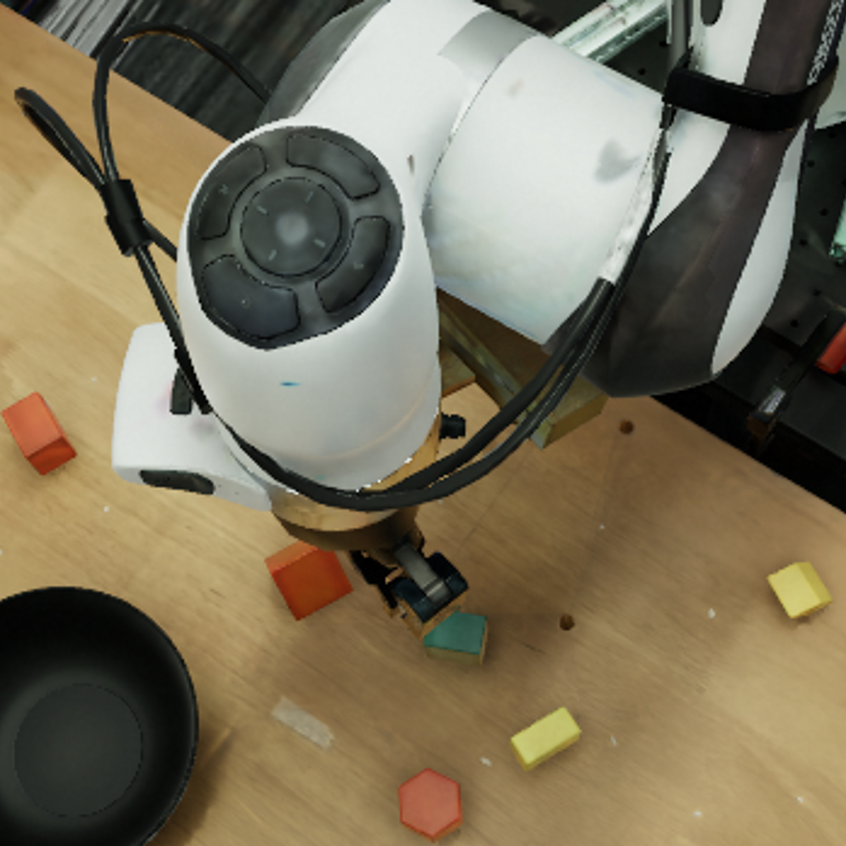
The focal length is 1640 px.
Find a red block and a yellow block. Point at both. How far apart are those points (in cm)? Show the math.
Red block: pixel (30, 427), depth ≈ 102.8 cm
Yellow block: pixel (558, 721), depth ≈ 94.3 cm
Difference across the image ≈ 36.3 cm
Depth difference = 102.8 - 94.3 = 8.5 cm
Distance = √(difference across the image² + depth difference²) = √(36.3² + 8.5²) = 37.3 cm
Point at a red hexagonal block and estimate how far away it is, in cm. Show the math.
Pixel: (439, 801)
Edges: (427, 768), (434, 843)
Apparent span = √((434 - 427)² + (843 - 768)²) = 75 px
Real span ≈ 4.2 cm
Distance from the camera = focal length × real span / apparent span = 1640 × 4.2 / 75 = 91.8 cm
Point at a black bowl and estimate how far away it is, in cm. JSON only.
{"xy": [93, 745], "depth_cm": 99.2}
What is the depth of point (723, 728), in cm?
96.1
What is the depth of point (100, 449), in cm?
106.1
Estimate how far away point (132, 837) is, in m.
0.96
